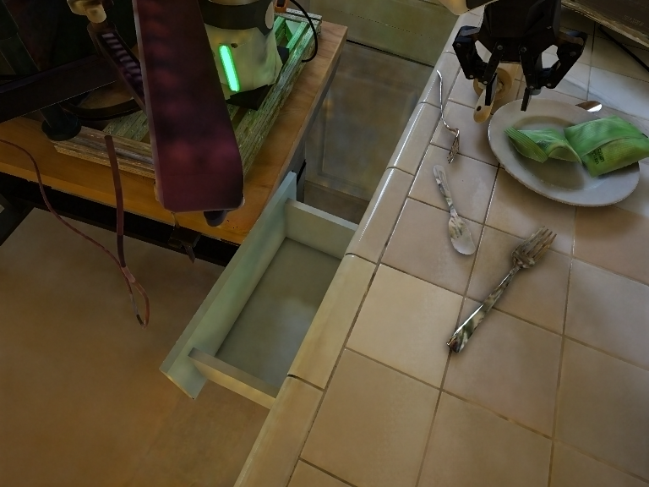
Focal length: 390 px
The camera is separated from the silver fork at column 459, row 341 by 41.8 cm.
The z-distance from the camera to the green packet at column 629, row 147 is 54.7 cm.
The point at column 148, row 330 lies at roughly 133.2 cm from the camera.
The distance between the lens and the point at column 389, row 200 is 51.9 cm.
